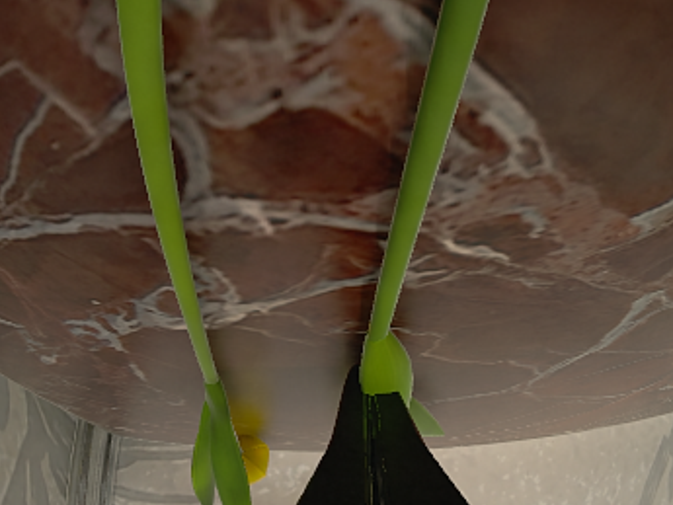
the depth at point (145, 217)?
(a) 91mm
(b) 65mm
-> (b)
the depth at point (435, 195)?
(a) 433mm
(b) 118mm
(c) 225mm
(d) 61mm
-> (d)
the depth at point (588, 348)?
(a) 60mm
(b) 115mm
-> (b)
